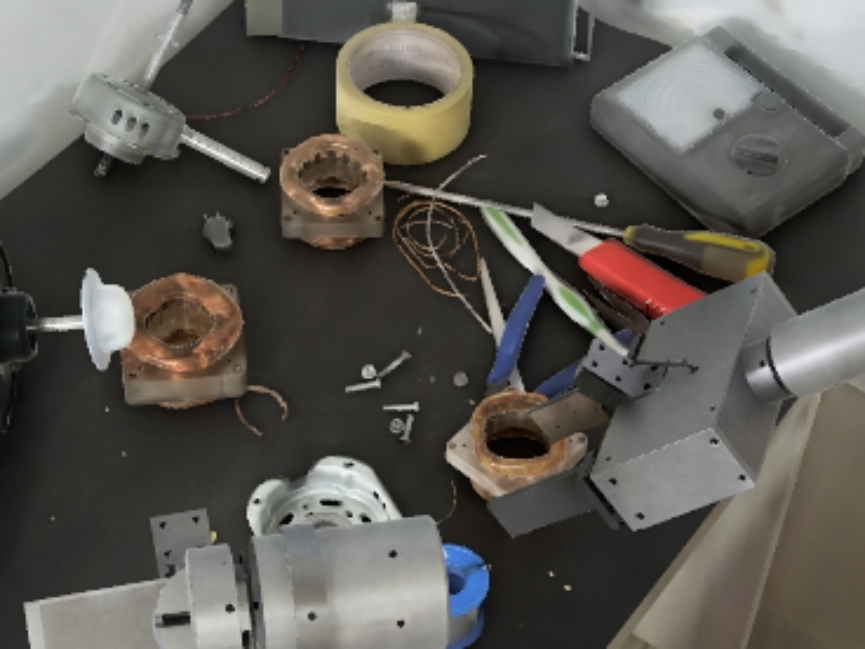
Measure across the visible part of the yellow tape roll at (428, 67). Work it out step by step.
Actual size ≈ 10.8 cm
Opposite edges: (404, 21), (404, 164)
Apparent size = 164 − 21 = 143 px
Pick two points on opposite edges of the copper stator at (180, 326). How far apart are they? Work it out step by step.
Actual size ≈ 8.6 cm
Opposite edges: (176, 275), (187, 406)
Apparent size = √((187 − 176)² + (406 − 275)²) = 131 px
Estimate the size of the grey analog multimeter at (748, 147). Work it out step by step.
Actual size ≈ 16.2 cm
Opposite edges: (651, 63), (810, 202)
Apparent size = √((810 − 651)² + (202 − 63)²) = 211 px
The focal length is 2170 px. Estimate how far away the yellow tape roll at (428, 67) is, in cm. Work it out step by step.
Depth = focal length × actual size / apparent size = 2170 × 10.8 / 143 = 163.9 cm
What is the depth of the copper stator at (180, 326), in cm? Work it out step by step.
Depth = focal length × actual size / apparent size = 2170 × 8.6 / 131 = 142.5 cm
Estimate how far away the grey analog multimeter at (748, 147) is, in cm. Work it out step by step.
Depth = focal length × actual size / apparent size = 2170 × 16.2 / 211 = 166.6 cm
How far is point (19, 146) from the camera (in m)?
1.542
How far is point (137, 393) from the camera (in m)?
1.373
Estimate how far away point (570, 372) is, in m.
1.449
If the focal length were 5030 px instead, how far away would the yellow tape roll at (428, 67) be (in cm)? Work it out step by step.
Depth = focal length × actual size / apparent size = 5030 × 10.8 / 143 = 379.9 cm
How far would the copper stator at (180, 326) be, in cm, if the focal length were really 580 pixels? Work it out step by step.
Depth = focal length × actual size / apparent size = 580 × 8.6 / 131 = 38.1 cm
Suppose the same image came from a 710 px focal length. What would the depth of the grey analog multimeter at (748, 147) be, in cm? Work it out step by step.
Depth = focal length × actual size / apparent size = 710 × 16.2 / 211 = 54.5 cm
